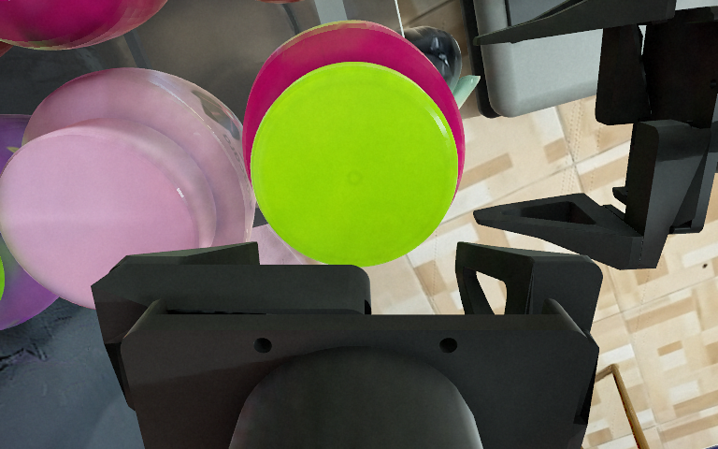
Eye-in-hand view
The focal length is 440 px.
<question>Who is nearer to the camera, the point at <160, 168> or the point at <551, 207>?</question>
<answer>the point at <160, 168></answer>
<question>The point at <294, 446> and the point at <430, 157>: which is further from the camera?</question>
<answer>the point at <430, 157></answer>
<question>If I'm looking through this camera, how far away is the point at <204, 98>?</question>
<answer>about 251 mm</answer>
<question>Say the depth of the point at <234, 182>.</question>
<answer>about 221 mm</answer>
